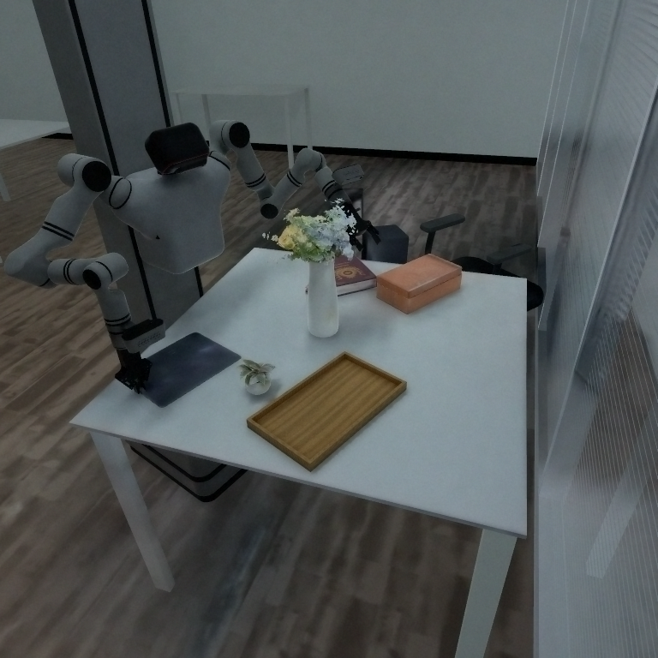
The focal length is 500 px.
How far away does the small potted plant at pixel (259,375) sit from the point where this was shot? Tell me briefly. Around 1.21 m.
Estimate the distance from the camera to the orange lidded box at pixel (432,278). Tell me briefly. Around 1.56 m.
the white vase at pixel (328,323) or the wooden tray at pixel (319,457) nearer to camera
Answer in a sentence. The wooden tray is in front.
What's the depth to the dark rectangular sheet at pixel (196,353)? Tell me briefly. 1.40 m.
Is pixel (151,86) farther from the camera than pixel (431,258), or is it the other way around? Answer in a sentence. Pixel (431,258) is the farther one.
